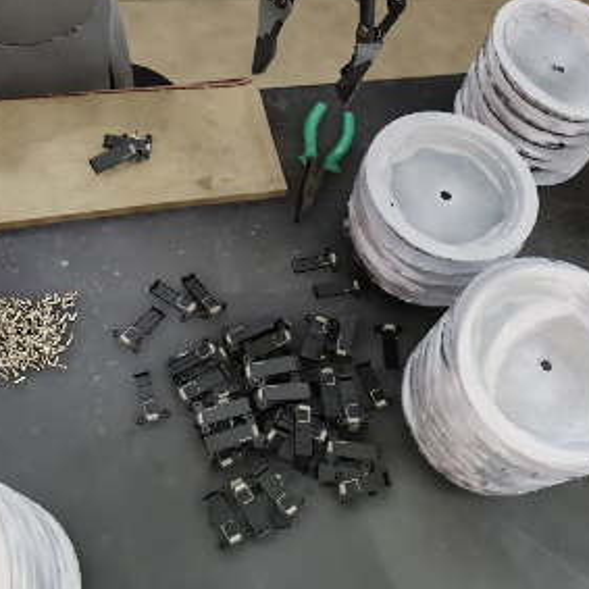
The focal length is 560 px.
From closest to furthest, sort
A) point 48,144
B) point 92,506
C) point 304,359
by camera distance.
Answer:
point 92,506 < point 304,359 < point 48,144

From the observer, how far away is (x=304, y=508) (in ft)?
1.566

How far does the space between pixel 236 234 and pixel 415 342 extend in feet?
0.726

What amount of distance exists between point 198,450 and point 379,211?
270mm

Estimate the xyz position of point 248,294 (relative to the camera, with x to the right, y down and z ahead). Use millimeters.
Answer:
(-46, 3, 575)

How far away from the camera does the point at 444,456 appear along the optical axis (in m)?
0.465

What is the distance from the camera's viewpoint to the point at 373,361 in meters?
0.558

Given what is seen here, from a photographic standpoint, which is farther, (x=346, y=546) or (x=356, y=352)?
(x=356, y=352)

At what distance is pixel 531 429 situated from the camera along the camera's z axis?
0.402 m

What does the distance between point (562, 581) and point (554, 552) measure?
2.6 cm

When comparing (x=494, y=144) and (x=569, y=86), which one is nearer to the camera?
(x=494, y=144)

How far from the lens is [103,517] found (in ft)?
1.487

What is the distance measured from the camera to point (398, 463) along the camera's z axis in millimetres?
509

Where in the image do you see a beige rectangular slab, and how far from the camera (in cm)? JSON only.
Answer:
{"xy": [234, 155], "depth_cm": 64.2}

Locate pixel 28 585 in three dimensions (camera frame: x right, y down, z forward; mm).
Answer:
(-148, 163, 296)

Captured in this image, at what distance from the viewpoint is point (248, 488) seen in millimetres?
470

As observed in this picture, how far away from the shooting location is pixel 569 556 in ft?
1.595

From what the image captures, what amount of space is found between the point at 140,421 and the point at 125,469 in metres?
0.043
